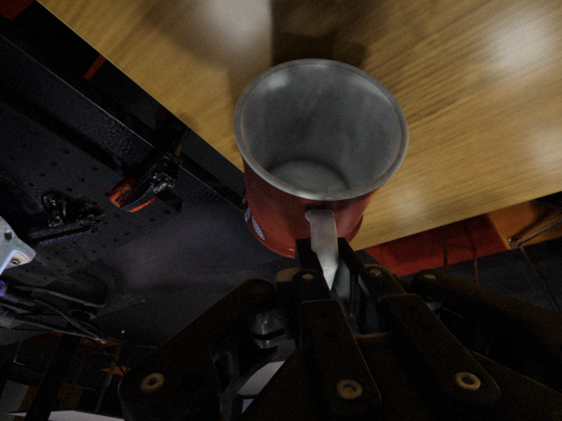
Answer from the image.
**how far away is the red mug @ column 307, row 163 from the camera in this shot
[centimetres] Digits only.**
27.2

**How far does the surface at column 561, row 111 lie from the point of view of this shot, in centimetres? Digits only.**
24.4

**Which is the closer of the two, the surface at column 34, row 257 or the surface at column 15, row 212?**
surface at column 15, row 212

